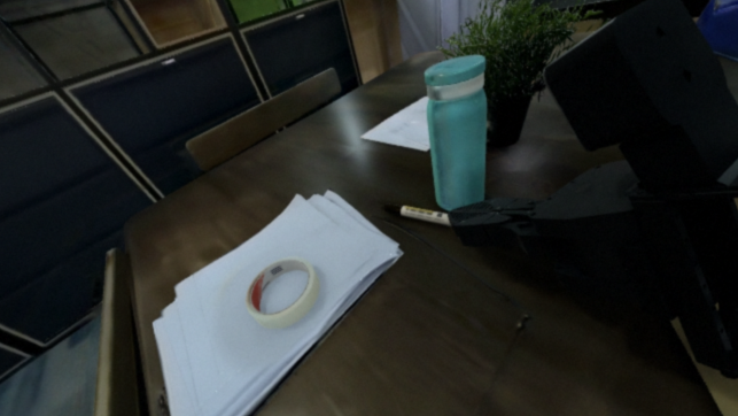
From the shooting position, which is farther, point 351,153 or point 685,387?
point 351,153

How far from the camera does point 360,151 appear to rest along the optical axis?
640 millimetres

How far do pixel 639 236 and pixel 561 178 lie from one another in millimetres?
311

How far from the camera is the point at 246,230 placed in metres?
0.49

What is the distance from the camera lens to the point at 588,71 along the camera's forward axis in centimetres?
11.4

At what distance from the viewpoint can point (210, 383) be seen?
267mm

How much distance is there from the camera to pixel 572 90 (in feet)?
0.40

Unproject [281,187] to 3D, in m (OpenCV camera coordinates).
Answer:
(-0.218, -0.049, 0.590)

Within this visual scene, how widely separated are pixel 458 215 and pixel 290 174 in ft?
1.53

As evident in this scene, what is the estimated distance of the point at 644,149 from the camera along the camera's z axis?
0.12 m

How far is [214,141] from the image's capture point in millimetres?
1133

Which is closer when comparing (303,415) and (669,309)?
(669,309)

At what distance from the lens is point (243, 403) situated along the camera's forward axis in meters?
0.25

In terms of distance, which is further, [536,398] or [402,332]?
[402,332]

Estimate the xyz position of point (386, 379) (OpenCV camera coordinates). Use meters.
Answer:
(0.012, 0.162, 0.246)

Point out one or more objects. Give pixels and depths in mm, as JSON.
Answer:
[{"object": "teal water bottle", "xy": [464, 140], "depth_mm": 321}, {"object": "marker", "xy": [437, 217], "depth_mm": 376}, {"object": "green potted plant", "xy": [499, 106], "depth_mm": 445}, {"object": "masking tape roll", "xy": [253, 305], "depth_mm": 307}]

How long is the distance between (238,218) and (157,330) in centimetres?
24.3

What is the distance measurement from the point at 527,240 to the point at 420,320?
0.14 metres
